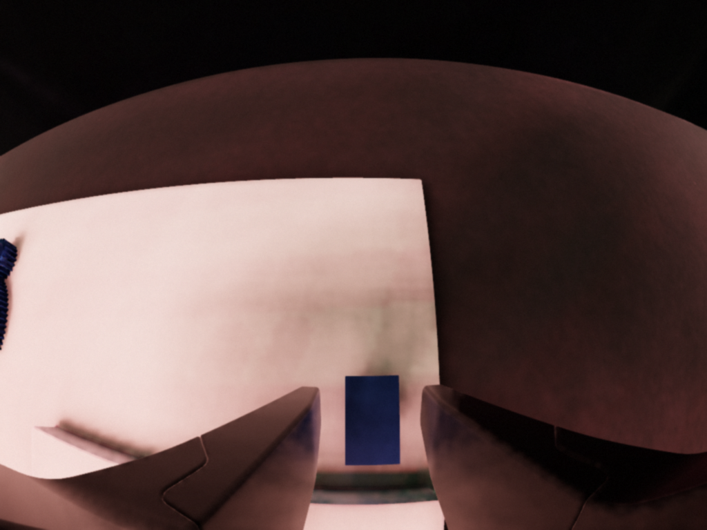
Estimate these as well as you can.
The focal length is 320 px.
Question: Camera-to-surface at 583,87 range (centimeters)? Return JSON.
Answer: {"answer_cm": 17.6}

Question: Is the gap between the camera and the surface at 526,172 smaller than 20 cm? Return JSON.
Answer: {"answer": true}

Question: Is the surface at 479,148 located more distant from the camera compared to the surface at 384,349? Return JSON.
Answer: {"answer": true}

